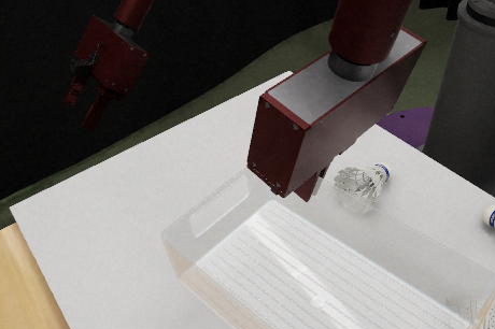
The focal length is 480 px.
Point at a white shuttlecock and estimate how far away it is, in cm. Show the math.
Location: (381, 171)
Edges: (346, 166), (381, 186)
Size in pixels = √((381 - 346)² + (186 - 166)²) = 40 px
Real size ≈ 4.9 cm
Depth = focal length × real size / size in pixels = 480 × 4.9 / 40 = 58.8 cm
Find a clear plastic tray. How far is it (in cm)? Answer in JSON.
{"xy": [399, 325], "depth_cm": 42.8}
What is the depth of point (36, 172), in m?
1.635
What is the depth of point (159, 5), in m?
1.615
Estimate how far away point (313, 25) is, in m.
2.290
